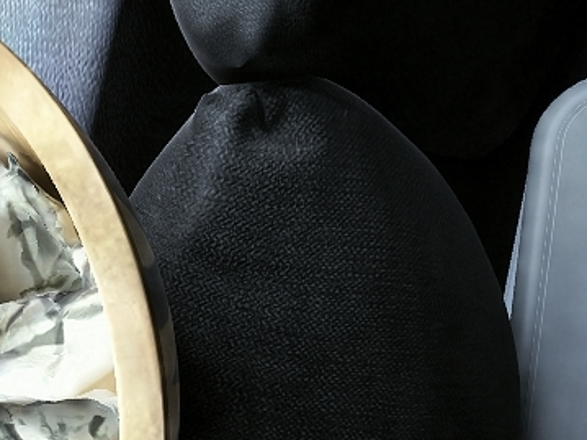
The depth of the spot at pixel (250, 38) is 289 millimetres.
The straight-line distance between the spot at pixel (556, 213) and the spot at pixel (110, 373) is 337 millimetres.
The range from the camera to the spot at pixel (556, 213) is 468 millimetres.
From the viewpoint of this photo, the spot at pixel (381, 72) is 383 millimetres away.
